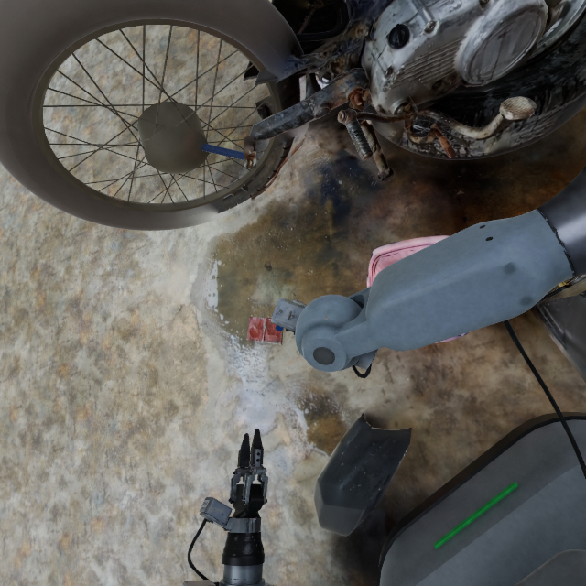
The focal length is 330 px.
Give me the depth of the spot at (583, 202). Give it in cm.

26.3 cm

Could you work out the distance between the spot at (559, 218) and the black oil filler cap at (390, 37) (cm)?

39.9 cm

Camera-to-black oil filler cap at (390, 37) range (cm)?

49.7 cm

